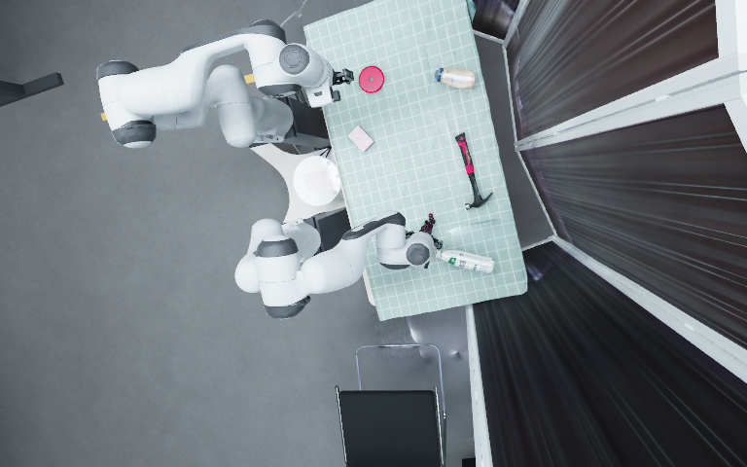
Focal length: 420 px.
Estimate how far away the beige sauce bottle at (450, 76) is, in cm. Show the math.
Real size: about 15.0 cm
Endpoints: (434, 73), (475, 81)
Apparent size = sqrt((475 - 434)^2 + (81 - 73)^2) = 42 px
Distance from the camera = focal length * real size / apparent size = 420 * 15.0 / 42 = 150.0 cm
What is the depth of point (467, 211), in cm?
160.1
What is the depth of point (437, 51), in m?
1.532
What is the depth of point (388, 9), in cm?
154.0
